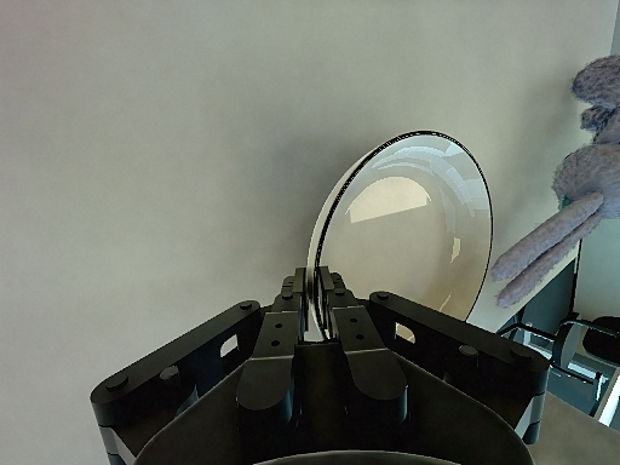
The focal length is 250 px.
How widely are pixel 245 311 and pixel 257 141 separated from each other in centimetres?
10.6

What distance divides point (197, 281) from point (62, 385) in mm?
78

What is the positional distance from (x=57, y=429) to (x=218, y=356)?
116 millimetres

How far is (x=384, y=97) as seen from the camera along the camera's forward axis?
207 millimetres

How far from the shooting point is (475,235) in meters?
0.224

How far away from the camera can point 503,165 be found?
338mm

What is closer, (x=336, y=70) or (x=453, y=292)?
(x=336, y=70)

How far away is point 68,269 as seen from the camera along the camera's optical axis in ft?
0.389

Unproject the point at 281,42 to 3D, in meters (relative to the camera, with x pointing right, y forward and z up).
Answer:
(-0.018, 0.155, 0.119)

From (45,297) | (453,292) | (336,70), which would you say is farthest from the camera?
(453,292)

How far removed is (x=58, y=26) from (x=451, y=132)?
0.994 feet

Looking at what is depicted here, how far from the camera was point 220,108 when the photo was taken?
0.143m

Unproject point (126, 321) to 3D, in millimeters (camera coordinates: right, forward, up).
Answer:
(-100, 135, -49)

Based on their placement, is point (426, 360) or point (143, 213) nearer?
point (426, 360)

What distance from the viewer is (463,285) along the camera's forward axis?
230 mm

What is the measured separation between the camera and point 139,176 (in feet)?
0.419

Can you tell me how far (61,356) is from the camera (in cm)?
12.2

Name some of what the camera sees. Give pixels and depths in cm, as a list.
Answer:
- purple rabbit doll (595,162): 30.4 cm
